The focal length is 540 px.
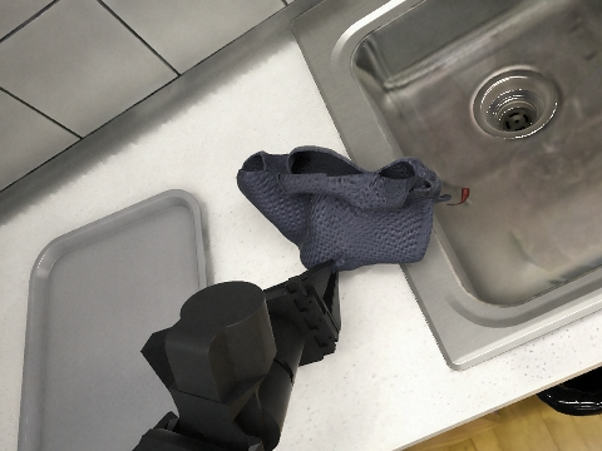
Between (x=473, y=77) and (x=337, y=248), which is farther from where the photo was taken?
(x=473, y=77)

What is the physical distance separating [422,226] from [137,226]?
436 millimetres

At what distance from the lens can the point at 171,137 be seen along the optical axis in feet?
2.705

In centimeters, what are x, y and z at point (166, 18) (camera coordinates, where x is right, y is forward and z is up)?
(-19.1, 77.0, 29.4)

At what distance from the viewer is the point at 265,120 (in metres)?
0.753

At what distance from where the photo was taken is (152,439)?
0.351 m

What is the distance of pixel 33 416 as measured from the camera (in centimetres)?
73.0

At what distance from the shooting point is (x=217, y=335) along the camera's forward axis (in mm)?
333

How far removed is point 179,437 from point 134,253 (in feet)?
1.483

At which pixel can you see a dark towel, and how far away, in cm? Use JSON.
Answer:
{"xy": [358, 236], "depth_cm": 53.3}

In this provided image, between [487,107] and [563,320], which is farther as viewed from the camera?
[487,107]

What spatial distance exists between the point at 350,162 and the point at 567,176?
0.318 metres

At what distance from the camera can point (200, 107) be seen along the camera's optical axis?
82.0cm

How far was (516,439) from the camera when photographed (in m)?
1.215

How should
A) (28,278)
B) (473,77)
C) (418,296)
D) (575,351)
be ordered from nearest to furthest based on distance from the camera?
1. (575,351)
2. (418,296)
3. (473,77)
4. (28,278)

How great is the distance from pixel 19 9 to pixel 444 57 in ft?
1.901

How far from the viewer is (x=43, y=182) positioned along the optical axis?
92.2cm

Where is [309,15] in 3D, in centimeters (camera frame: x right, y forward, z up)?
(1.2, 78.2, 30.7)
